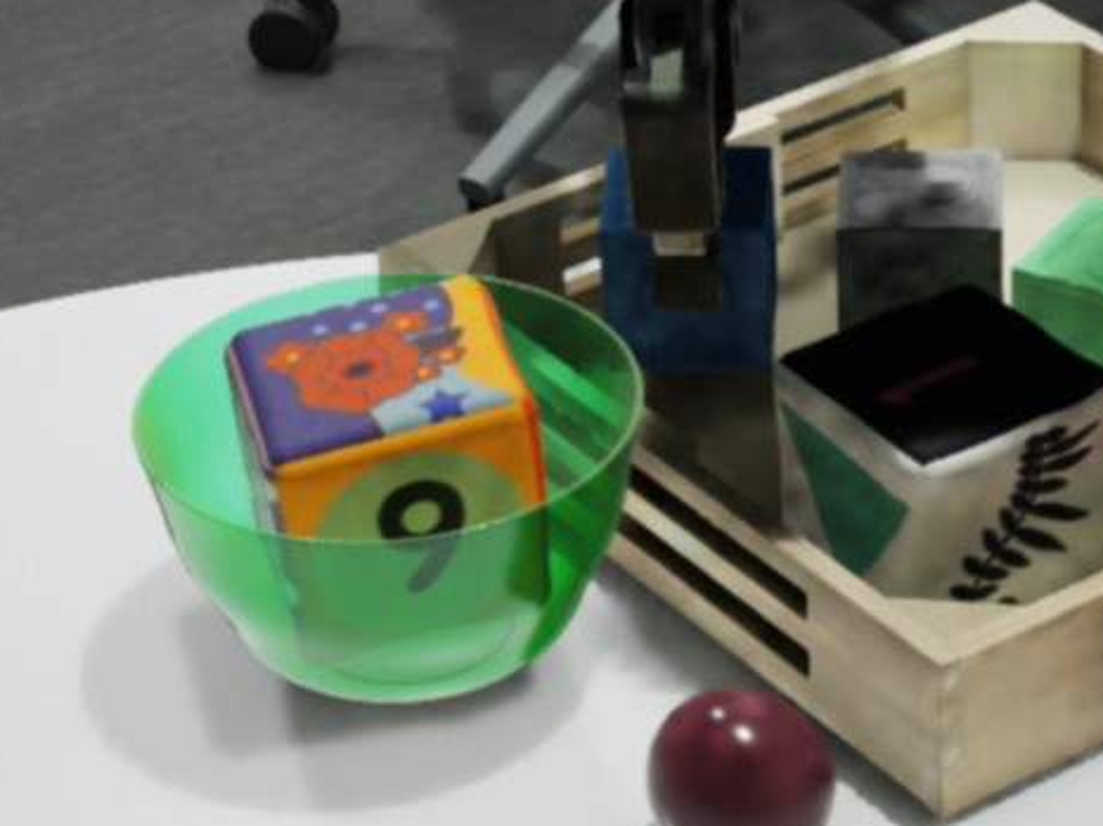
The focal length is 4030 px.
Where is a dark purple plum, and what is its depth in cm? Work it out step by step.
Position in the image: (730, 753)
Edge pixels: (646, 781), (834, 781)
Span in the image = 834 - 646 = 188 px
Real span ≈ 5.2 cm
Distance = focal length * real span / span in the image = 4030 * 5.2 / 188 = 111.5 cm
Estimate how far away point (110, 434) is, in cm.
135.0
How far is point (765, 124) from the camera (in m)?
1.39
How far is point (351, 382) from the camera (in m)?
1.18
